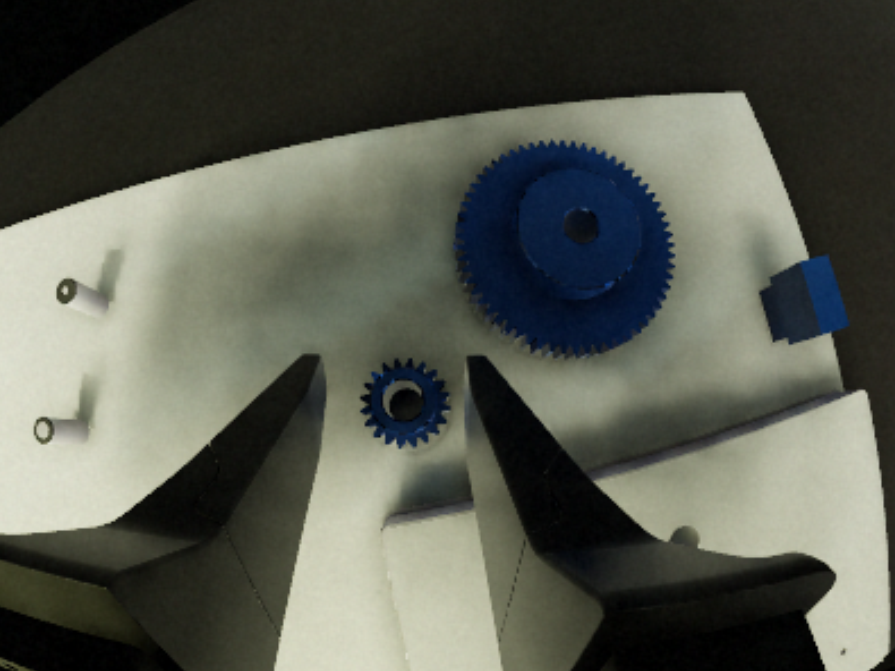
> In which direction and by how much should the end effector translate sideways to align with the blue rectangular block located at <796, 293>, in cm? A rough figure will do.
11 cm to the right
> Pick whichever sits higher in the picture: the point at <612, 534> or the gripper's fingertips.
the gripper's fingertips
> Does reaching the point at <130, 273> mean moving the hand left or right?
left
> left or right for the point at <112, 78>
left
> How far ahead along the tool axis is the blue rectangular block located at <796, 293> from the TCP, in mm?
~22 mm
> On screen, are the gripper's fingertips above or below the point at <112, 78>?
below
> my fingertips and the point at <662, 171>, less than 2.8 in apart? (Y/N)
N
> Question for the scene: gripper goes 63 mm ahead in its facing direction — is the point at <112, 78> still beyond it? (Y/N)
Y
